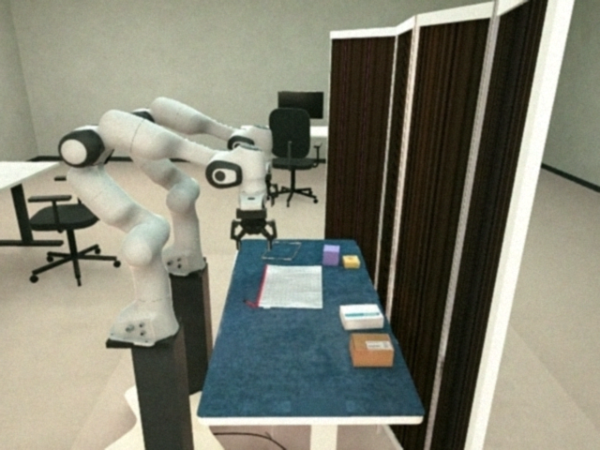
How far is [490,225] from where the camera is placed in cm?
93.7

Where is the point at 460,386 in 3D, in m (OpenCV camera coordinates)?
(0.400, 0.403, 1.112)

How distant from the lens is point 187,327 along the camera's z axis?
2029 mm

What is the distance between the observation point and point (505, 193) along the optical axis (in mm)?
835

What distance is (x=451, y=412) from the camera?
1.219 meters

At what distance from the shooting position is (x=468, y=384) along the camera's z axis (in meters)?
1.020

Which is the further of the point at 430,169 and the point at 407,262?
the point at 407,262

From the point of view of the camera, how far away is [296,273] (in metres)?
1.967

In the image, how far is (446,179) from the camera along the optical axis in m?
1.369

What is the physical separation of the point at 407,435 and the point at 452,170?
1090mm

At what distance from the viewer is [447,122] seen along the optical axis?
1.339 metres

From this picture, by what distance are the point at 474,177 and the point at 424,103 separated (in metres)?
0.365

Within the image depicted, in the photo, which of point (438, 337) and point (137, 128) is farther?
point (438, 337)

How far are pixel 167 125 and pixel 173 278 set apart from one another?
2.153ft

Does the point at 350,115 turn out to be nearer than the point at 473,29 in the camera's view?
No

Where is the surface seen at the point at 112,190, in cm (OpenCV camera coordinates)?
(-55.7, -10.2, 133.0)

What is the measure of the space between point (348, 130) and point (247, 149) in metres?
1.212
